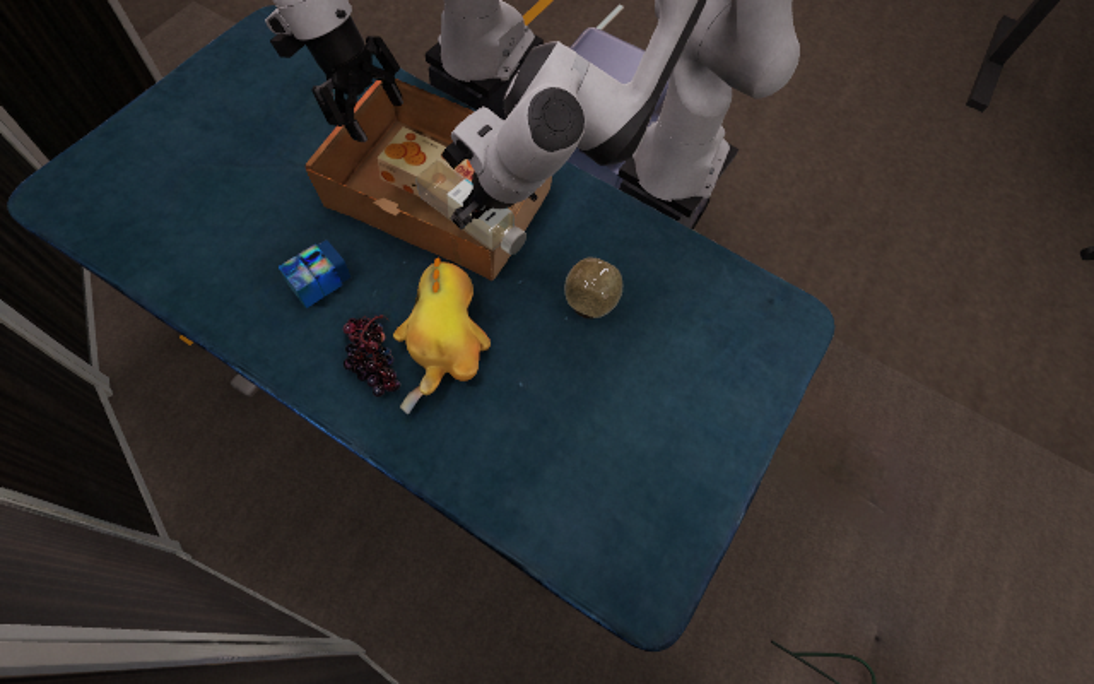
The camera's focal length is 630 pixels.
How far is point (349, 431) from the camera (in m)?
1.020
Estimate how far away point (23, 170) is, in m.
1.666
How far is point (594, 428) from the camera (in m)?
1.056
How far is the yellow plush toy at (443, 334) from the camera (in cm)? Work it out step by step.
True size ≈ 24.6 cm
Opposite edges: (406, 412), (470, 280)
Size in the image = √((470 − 406)² + (412 − 280)²) = 147 px
Distance = focal length × true size / size in the image = 630 × 24.6 / 147 = 105.4 cm
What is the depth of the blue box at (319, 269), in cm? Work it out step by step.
True size ≈ 9.8 cm
Opposite edges: (290, 288), (340, 256)
Size in the image = √((340 − 290)² + (288 − 256)²) = 59 px
Distance = focal length × true size / size in the image = 630 × 9.8 / 59 = 104.6 cm
